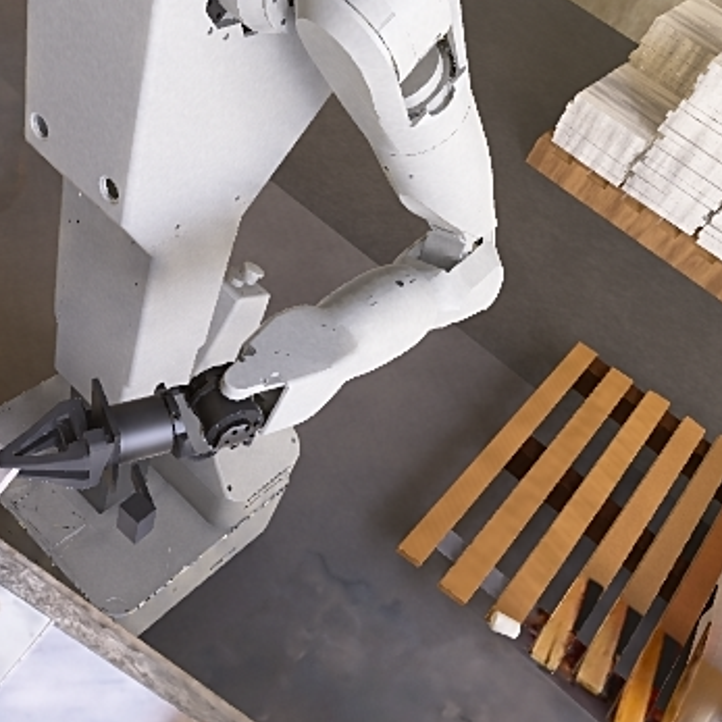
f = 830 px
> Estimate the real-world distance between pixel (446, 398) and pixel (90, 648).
1.65 m.
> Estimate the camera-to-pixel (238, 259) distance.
2.45 m.
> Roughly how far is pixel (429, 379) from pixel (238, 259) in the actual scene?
0.66 m.
